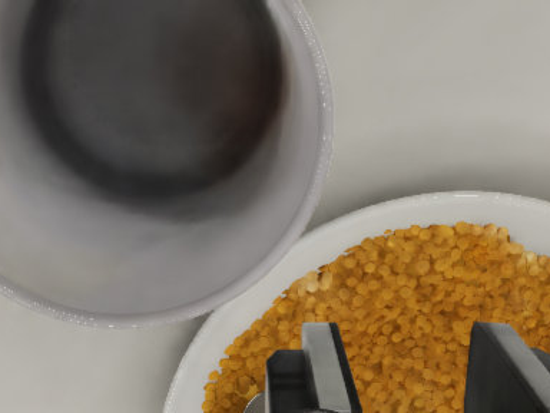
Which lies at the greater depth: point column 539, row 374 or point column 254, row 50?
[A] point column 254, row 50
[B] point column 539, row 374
A
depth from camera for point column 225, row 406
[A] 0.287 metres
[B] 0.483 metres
A
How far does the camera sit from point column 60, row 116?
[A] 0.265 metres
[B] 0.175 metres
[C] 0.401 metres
A
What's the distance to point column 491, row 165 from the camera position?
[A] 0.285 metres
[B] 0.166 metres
A
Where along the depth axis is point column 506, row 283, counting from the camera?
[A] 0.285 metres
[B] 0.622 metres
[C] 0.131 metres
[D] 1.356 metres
A
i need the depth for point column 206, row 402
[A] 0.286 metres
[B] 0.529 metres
A
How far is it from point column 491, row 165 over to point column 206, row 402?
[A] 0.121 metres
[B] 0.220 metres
A
